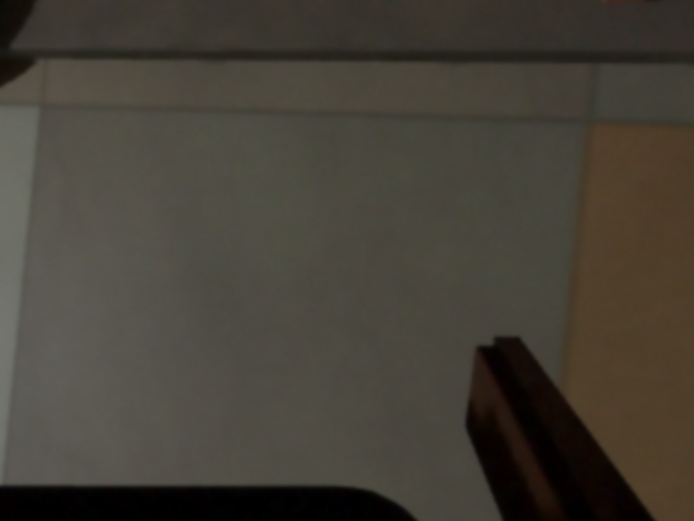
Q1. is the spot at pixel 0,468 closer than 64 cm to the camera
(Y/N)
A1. Y

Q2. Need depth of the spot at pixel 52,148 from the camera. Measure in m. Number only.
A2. 0.422

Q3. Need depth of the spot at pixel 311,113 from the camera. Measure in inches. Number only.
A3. 15.4

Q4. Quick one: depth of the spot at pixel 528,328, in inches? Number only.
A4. 14.3

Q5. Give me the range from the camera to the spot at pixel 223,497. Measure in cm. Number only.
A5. 1.9

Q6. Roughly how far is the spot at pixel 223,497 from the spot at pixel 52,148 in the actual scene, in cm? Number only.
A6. 44.5

